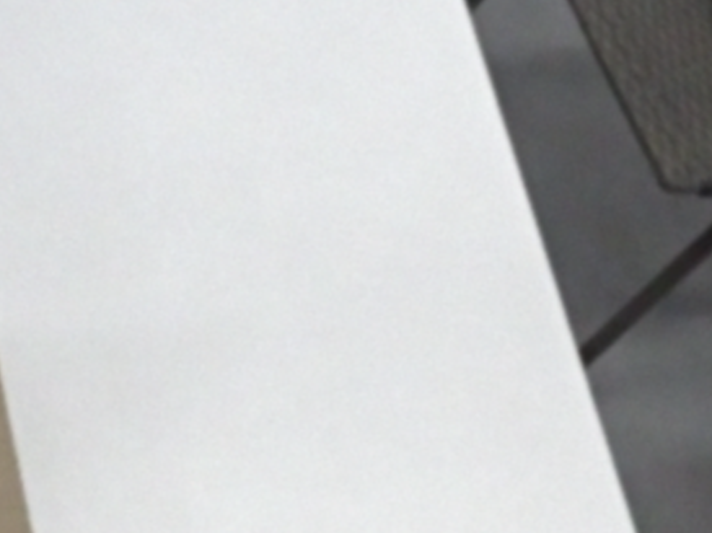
Depth estimate for the point at (322, 350), please.
(A) 610mm
(B) 862mm
(C) 1724mm
(D) 1219mm
B
Which one is more in the foreground, the point at (208, 270) or the point at (705, 53)?
(A) the point at (705, 53)
(B) the point at (208, 270)
B
Estimate depth: the point at (384, 283).
(A) 1270mm
(B) 449mm
(C) 898mm
(D) 635mm
C
Is the point at (583, 355) set back farther from the camera than the point at (583, 472)?
(A) No
(B) Yes
B
